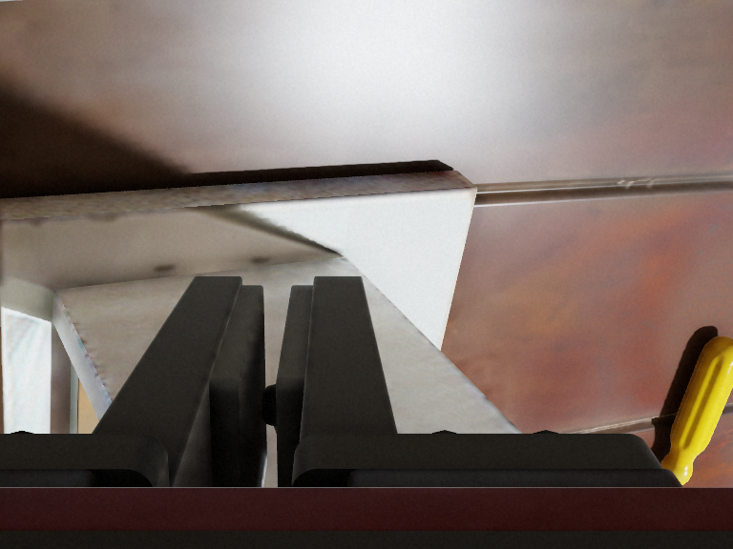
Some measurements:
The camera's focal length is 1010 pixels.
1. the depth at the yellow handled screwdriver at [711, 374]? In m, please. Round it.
0.48
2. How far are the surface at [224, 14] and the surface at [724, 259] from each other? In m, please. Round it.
0.27
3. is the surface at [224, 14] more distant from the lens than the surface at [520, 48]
no
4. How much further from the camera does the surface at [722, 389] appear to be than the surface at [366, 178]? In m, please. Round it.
0.13
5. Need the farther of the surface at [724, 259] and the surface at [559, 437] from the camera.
surface at [724, 259]
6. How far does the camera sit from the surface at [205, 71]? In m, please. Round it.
0.30
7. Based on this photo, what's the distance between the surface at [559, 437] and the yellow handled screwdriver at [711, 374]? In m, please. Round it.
0.43
